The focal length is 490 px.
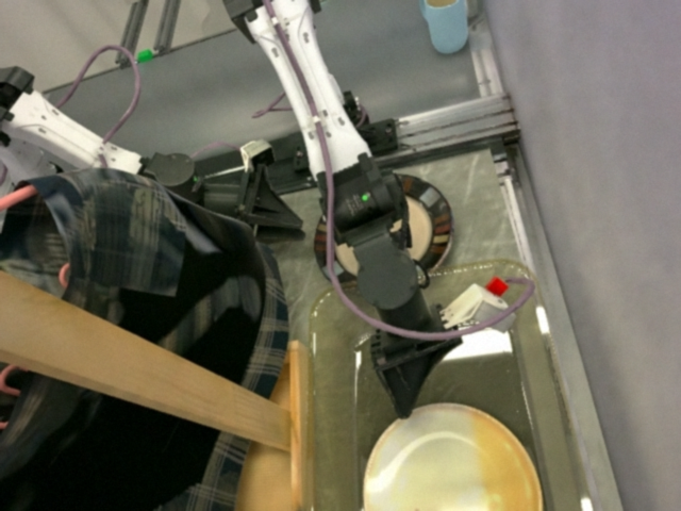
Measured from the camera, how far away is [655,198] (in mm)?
286

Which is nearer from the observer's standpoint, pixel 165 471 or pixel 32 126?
pixel 165 471

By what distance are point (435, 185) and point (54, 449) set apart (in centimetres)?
63.9

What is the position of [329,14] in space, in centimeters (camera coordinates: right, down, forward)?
(-2.6, -56.6, 116.3)

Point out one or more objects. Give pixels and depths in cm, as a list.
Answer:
- light blue mug (451,38): 93.4 cm
- pink hanger (5,200): 37.3 cm

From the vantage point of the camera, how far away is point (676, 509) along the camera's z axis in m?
0.363

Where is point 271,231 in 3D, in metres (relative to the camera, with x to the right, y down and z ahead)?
(-0.108, -0.038, 0.779)

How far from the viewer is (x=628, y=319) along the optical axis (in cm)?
39.3

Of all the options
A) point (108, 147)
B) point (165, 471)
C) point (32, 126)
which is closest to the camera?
point (165, 471)

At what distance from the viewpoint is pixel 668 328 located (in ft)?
1.004

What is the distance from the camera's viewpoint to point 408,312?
534mm

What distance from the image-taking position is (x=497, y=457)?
1.948ft

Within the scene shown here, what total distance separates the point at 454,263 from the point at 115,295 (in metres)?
0.487

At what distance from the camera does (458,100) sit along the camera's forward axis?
0.901 m

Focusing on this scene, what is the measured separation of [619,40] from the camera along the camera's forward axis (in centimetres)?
29.4

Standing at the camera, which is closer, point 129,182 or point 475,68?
point 129,182

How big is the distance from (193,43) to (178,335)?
3.387 feet

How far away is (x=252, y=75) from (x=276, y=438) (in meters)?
0.839
